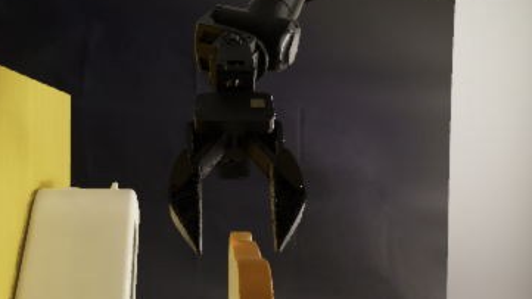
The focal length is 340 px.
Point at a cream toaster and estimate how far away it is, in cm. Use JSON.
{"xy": [61, 287], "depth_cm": 50.0}
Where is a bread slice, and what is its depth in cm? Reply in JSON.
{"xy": [246, 283], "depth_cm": 15.5}
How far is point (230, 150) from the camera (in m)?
0.36
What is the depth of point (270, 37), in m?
0.46
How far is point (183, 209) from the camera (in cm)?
27.6
